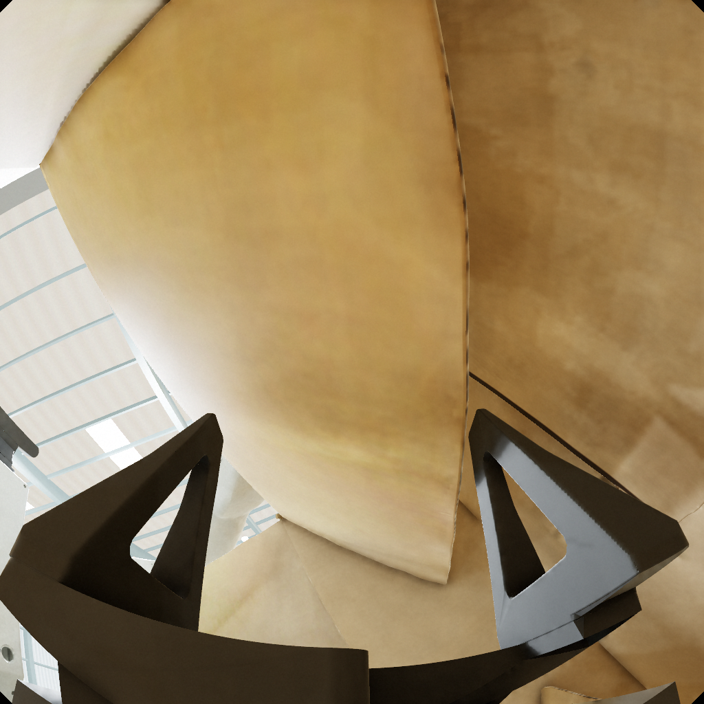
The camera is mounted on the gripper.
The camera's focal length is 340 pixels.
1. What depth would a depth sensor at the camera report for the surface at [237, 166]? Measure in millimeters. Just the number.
62
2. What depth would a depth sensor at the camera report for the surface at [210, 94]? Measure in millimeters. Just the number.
51
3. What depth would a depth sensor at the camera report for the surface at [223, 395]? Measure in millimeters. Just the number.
148
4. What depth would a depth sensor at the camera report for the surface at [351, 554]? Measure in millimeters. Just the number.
283
